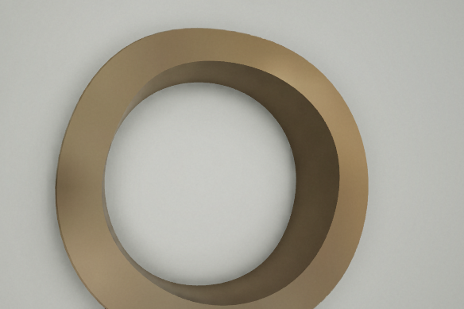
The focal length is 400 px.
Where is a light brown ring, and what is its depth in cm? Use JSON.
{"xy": [295, 277], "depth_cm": 12.1}
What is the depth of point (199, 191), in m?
0.14
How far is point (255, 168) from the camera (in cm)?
15.1
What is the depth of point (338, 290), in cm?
15.0
